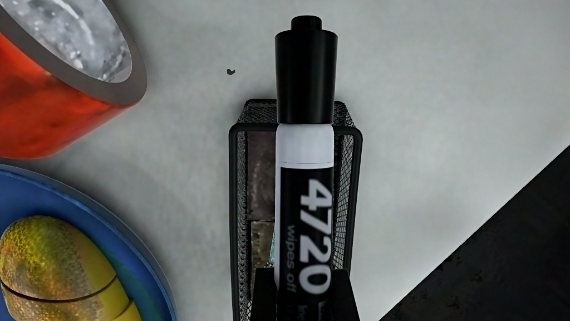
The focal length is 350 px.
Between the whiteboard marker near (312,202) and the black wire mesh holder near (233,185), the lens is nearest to the whiteboard marker.
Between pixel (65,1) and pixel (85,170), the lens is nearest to pixel (65,1).
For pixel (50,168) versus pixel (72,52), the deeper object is pixel (50,168).
